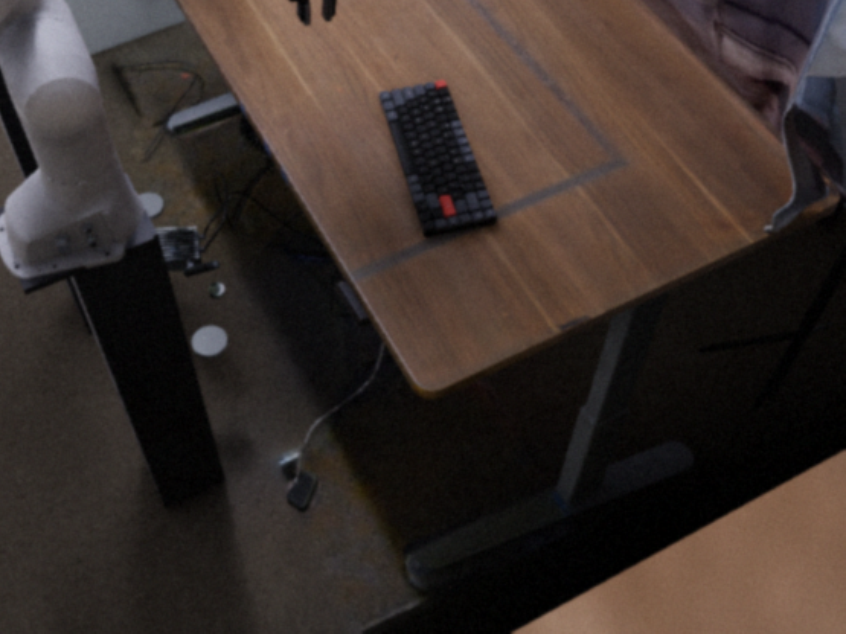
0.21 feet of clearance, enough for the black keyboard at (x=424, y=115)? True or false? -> false
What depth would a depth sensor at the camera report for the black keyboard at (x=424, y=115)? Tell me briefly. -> Around 5.7 feet.
